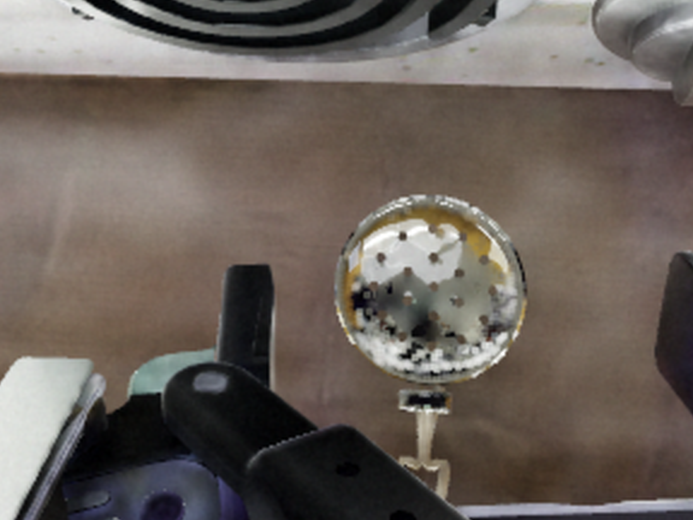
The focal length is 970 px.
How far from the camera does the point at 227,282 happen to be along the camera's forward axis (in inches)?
5.96

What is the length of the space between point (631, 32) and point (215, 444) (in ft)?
0.581

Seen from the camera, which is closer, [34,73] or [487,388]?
[487,388]

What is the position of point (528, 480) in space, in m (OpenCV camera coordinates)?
(0.051, 0.062, 0.272)

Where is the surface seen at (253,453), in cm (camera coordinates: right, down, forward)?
(-1.0, 2.1, 10.3)

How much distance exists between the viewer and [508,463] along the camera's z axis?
27.4 cm

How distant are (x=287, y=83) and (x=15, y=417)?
0.712 feet

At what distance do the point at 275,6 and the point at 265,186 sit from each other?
8.7 centimetres

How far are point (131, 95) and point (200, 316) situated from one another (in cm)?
7.6

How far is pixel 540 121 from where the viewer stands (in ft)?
0.968

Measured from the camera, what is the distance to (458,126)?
0.975 feet

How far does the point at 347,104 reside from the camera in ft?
0.993

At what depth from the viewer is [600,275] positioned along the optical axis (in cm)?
28.3

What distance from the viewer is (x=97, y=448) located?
11.1cm

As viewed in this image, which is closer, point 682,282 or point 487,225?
point 682,282

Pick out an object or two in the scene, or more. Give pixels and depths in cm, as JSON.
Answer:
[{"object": "slotted ladle", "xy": [383, 335], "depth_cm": 23.2}]

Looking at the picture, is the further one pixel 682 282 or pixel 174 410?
pixel 682 282

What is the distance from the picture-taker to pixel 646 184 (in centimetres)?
28.7
